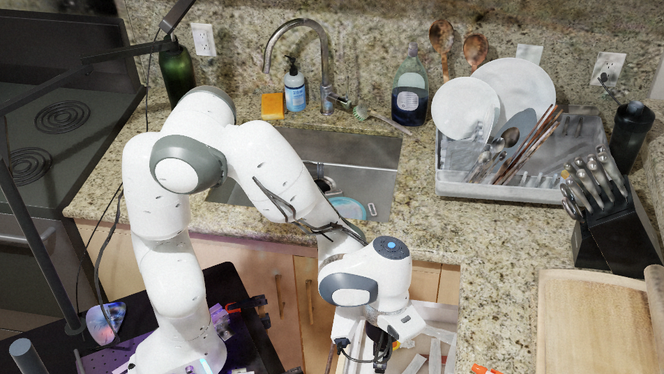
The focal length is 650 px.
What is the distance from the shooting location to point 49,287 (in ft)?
6.748

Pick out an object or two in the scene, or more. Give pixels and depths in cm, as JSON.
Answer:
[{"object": "dish soap bottle", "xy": [411, 95], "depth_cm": 195.1}, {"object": "black cylindrical container", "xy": [625, 127], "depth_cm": 171.8}]

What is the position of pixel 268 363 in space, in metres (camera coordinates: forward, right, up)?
(1.560, -0.152, -0.425)

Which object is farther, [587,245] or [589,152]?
[589,152]

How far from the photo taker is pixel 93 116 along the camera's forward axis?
82.84 inches

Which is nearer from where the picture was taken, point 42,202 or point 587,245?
point 587,245

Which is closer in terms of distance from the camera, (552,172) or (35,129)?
(552,172)

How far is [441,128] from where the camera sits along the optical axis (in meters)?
1.897

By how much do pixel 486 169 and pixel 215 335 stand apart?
2.659ft

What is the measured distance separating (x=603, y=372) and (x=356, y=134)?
102.0cm

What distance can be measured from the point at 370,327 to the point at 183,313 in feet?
1.204

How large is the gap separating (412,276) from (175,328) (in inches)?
27.31

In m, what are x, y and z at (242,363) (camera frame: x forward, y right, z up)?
(1.542, -0.214, -0.420)

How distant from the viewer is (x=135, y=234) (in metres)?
1.218

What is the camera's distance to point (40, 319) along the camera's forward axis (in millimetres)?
2212

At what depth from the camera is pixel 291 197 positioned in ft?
3.510

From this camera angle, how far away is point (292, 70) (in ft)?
6.659

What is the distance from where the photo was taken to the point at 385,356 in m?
1.355
